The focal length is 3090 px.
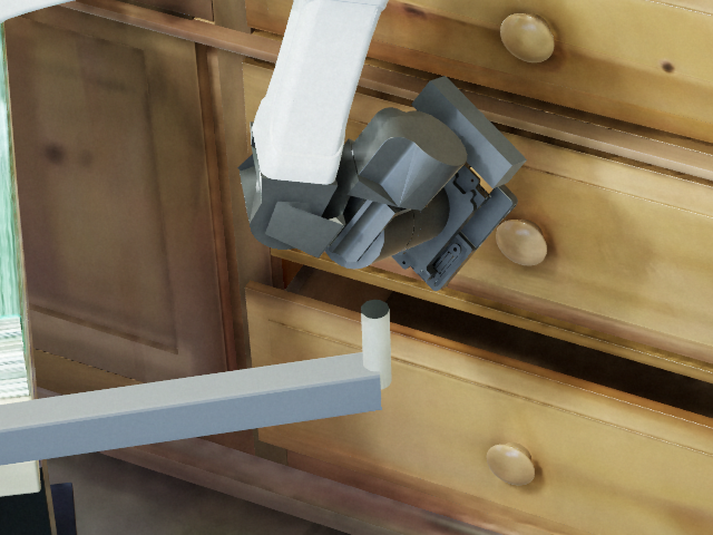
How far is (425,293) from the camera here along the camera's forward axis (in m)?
2.69

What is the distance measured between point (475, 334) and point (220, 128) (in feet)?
1.20

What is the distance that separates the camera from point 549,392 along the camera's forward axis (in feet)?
8.64

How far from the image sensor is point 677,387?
2854 mm

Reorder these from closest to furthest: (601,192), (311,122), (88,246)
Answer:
(311,122)
(601,192)
(88,246)

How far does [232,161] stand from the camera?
269.4 cm

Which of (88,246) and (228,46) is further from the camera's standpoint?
(88,246)

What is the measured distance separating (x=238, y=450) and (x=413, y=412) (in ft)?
0.91

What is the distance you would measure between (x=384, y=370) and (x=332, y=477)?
1.39m

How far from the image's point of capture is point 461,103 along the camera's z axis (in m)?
2.31

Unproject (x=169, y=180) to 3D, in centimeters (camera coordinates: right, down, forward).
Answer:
(-16.6, -7.8, 274.3)

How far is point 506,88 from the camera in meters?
2.49

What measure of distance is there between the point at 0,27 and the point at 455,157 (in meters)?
0.34

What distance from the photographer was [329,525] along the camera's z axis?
2905 millimetres

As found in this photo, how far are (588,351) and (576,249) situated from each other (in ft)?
1.19

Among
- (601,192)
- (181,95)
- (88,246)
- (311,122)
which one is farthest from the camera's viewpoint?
(88,246)

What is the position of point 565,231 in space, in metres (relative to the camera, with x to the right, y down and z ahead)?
(0.172, -0.030, 2.541)

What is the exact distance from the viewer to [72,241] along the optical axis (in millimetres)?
2867

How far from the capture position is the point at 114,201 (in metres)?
2.81

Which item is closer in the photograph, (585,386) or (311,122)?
(311,122)

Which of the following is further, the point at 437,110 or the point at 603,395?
the point at 603,395

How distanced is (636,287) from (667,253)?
51 millimetres

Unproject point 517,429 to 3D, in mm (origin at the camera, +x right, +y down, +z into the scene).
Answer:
(140, 140, 2675)
